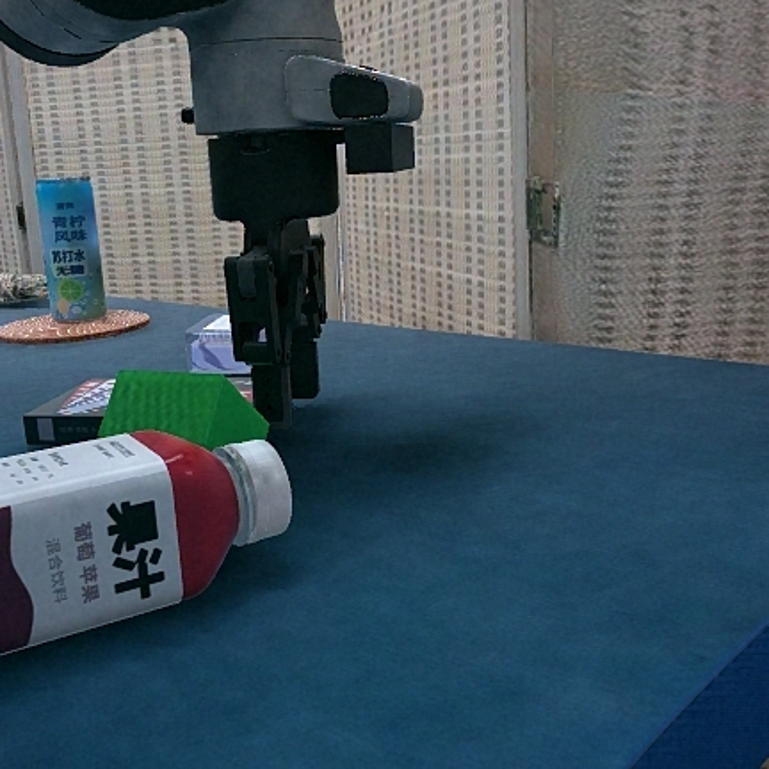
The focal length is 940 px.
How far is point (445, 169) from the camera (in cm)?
93.1
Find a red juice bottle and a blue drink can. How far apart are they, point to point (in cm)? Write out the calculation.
Red juice bottle: pixel (4, 522), depth ≈ 31.1 cm
Blue drink can: pixel (84, 291), depth ≈ 95.5 cm
Difference across the image ≈ 19.9 cm
Depth difference = 95.5 − 31.1 = 64.4 cm
Straight-line distance = √(difference across the image² + depth difference²) = √(19.9² + 64.4²) = 67.4 cm
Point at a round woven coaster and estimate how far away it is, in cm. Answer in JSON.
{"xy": [88, 331], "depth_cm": 91.5}
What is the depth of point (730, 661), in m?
0.303
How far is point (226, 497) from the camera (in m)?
0.359
